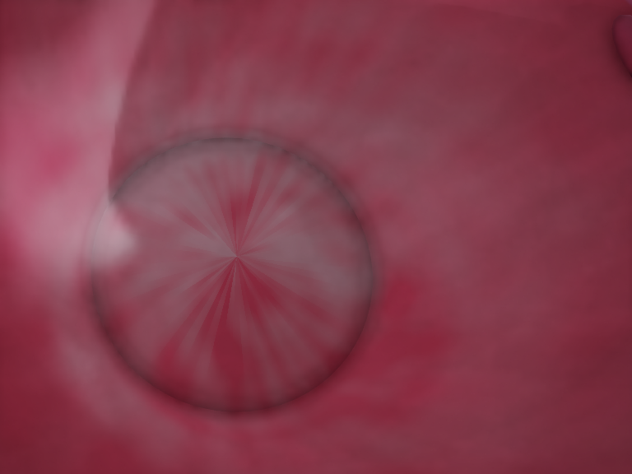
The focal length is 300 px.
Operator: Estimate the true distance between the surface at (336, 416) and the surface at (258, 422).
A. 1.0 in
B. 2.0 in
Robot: A. 1.0 in
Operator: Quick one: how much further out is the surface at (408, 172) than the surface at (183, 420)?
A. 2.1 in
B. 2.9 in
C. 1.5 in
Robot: C. 1.5 in
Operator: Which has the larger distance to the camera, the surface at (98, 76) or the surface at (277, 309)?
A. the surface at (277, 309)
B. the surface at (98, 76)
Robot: A. the surface at (277, 309)
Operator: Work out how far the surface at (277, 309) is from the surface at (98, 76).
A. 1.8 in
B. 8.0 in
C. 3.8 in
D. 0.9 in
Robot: C. 3.8 in
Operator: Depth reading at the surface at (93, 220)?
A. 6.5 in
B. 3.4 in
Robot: B. 3.4 in
